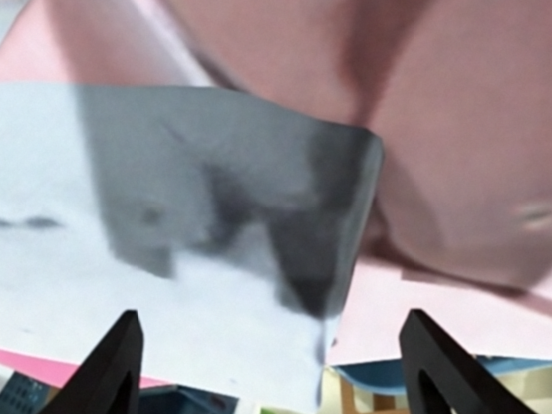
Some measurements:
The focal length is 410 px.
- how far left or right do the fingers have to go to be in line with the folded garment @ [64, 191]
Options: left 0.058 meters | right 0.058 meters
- left 0.058 meters
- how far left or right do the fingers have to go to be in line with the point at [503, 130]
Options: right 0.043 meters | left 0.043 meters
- right 0.043 meters
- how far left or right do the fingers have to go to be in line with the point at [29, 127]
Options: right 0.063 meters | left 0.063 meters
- left 0.063 meters
